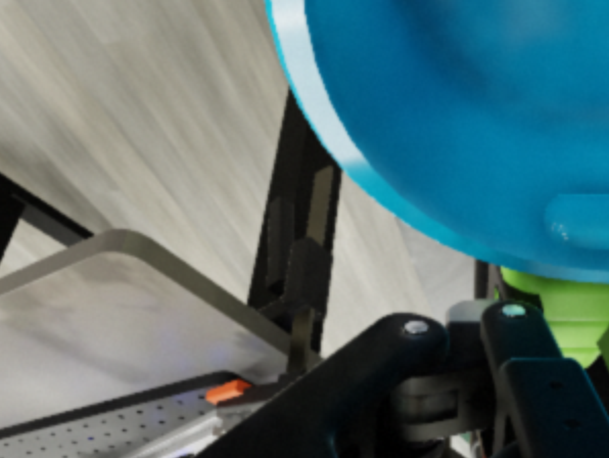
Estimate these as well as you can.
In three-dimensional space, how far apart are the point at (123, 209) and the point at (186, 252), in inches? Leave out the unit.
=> 7.9
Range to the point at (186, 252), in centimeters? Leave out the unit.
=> 182.9
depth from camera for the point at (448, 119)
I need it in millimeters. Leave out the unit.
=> 125
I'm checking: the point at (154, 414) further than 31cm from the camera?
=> yes
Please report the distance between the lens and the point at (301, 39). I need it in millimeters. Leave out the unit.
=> 91
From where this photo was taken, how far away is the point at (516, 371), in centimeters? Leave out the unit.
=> 9.4
